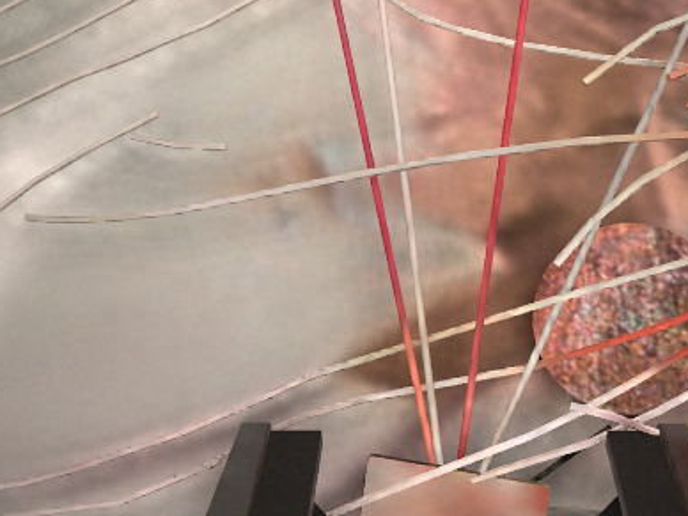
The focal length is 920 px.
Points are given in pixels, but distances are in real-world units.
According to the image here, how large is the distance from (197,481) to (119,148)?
62mm

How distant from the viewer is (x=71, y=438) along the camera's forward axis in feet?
0.526

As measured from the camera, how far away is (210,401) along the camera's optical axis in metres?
0.160

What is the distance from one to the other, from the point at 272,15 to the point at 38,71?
0.045m

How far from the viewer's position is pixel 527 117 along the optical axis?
16.7cm

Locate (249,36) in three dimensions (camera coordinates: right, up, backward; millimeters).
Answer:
(-18, 41, -176)

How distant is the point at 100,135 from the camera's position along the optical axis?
17.4cm

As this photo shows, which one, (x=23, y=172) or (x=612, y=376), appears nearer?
(x=612, y=376)

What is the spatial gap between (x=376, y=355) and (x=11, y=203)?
0.070 meters

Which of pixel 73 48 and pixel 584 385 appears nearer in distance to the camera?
pixel 584 385

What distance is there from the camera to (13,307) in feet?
0.548

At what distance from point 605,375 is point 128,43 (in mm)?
106

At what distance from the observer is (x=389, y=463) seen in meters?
0.145

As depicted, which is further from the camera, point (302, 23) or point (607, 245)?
point (302, 23)

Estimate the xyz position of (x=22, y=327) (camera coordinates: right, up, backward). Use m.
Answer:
(-0.056, -0.012, -0.166)

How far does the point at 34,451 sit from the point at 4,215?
0.043m

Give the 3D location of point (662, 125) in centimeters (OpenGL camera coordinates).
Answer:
(5.8, 2.4, -16.4)

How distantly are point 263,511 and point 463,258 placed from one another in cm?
6.1

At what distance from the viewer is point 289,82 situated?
6.80 inches

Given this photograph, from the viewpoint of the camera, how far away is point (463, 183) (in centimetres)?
16.5

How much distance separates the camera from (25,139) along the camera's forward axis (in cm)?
17.5
